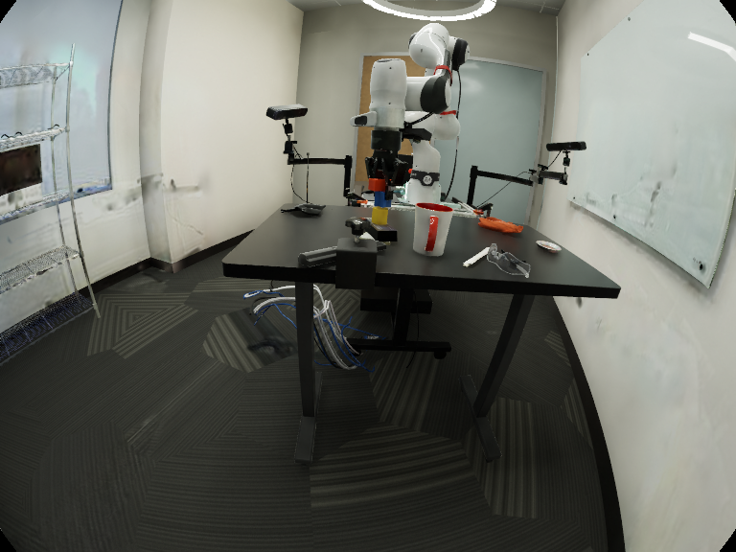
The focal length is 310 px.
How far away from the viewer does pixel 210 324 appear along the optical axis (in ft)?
5.863

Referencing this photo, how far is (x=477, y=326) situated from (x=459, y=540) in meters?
1.464

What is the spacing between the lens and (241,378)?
1.397 m

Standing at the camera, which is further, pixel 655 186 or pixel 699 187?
pixel 655 186

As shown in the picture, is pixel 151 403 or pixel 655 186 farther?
pixel 151 403

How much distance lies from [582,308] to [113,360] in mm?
2855

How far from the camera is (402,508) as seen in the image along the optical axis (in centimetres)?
85.5

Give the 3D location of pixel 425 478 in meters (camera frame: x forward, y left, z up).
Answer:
(0.973, -0.215, -0.763)

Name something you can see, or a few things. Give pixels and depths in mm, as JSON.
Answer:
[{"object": "orange cloth", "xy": [499, 227], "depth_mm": 970}, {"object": "black clamp mount", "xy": [357, 251], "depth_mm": 567}, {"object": "clear safety glasses", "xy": [511, 261], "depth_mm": 638}, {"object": "white mug", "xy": [439, 219], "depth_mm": 654}]

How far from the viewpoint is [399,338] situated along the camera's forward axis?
1.590 meters

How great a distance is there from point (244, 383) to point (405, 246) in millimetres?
1107

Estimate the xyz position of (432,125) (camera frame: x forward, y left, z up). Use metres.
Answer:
(1.074, -0.250, 0.583)

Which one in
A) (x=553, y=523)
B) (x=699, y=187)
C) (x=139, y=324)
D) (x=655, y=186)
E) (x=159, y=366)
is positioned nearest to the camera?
(x=699, y=187)

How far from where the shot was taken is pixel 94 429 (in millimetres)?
875

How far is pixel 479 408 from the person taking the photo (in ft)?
3.826

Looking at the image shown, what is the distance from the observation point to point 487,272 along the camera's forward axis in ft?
2.097

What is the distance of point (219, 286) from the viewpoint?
2.279 meters

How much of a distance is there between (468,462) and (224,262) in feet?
3.733
